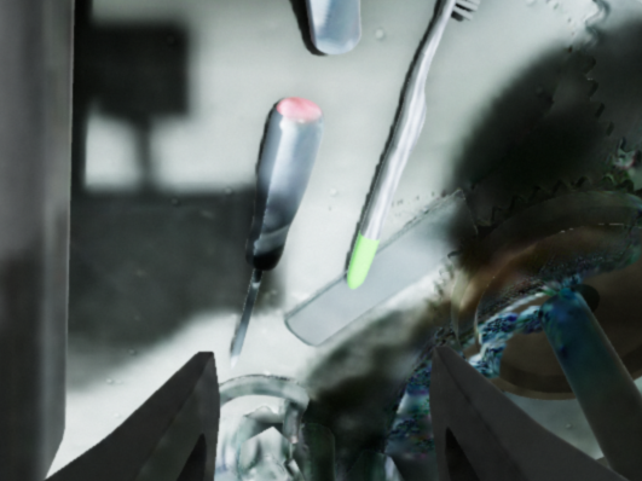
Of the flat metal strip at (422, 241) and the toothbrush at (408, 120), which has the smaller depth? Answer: toothbrush
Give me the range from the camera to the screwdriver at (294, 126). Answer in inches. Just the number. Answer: 10.6
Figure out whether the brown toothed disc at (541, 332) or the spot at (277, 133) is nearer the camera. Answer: spot at (277, 133)
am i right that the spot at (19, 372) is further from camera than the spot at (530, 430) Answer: Yes
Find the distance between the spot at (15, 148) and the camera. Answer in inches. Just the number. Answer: 7.1
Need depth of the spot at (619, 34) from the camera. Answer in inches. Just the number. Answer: 10.5
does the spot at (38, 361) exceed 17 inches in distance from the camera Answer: No
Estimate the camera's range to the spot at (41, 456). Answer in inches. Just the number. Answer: 10.7
